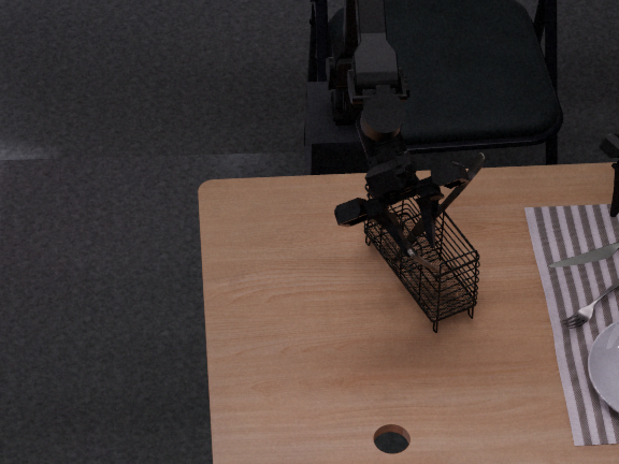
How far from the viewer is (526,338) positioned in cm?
311.9

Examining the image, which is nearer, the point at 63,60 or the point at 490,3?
the point at 490,3

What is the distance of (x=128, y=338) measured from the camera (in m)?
3.90

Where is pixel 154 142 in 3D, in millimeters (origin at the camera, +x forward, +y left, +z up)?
(4243, 305, 176)

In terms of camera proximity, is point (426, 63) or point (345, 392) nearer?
point (345, 392)

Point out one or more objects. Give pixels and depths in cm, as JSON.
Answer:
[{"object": "silver utensil", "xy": [477, 164], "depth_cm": 306.4}, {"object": "black wire cutlery holder", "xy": [422, 306], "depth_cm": 310.4}]

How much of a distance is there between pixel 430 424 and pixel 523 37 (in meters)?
1.03

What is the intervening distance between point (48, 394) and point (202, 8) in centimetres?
105.8

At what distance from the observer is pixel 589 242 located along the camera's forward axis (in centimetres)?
324.5

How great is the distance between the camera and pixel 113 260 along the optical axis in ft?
13.22

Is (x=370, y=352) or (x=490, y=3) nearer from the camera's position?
(x=370, y=352)

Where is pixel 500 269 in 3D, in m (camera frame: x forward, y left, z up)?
(3.209, -0.284, -0.055)

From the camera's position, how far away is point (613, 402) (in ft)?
9.91

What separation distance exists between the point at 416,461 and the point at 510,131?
0.87m

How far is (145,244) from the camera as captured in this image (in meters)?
4.06

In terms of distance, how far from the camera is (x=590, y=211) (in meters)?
3.29

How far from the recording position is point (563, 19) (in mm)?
4500

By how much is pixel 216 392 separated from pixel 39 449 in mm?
778
